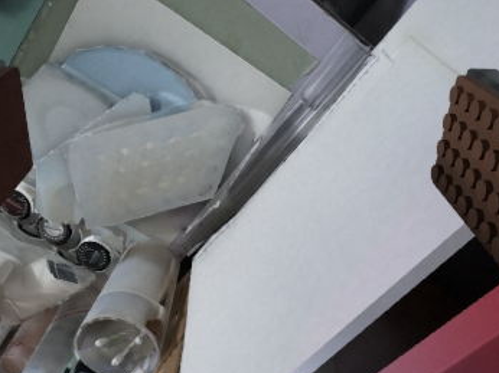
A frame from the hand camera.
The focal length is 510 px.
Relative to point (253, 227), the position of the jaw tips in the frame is higher.
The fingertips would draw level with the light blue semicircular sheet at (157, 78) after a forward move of 22.9cm.
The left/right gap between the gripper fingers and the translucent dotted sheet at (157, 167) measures 4.4cm left.
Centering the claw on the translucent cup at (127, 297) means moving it 5.9cm left and 18.9cm down.
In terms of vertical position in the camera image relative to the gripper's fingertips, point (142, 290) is further down.
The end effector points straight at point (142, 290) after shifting 5.1cm left and 19.1cm down.
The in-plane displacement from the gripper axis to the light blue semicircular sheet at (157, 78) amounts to 4.4cm left and 5.6cm down.
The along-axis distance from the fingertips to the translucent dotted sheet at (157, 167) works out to 21.5cm.
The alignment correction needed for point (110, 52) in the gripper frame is 7.6cm left and 4.0cm down.
